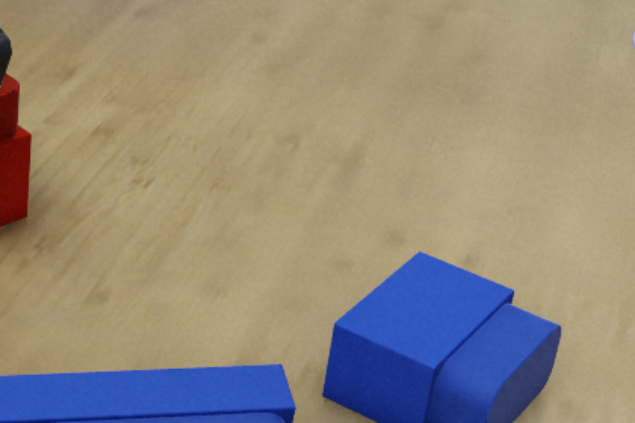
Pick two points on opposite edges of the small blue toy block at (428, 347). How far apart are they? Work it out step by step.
Real size: about 7.3 cm
Endpoints: (349, 310), (534, 398)
Size in pixels = sqrt((534 - 349)^2 + (398 - 310)^2) = 205 px
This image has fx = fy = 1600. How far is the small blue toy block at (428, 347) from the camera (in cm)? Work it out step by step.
Depth = focal length * real size / size in pixels = 1600 * 7.3 / 205 = 57.0 cm
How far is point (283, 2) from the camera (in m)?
0.869
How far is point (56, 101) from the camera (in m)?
0.741
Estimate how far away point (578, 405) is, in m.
0.565
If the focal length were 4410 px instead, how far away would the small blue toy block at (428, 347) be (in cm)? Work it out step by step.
Depth = focal length * real size / size in pixels = 4410 * 7.3 / 205 = 157.0 cm
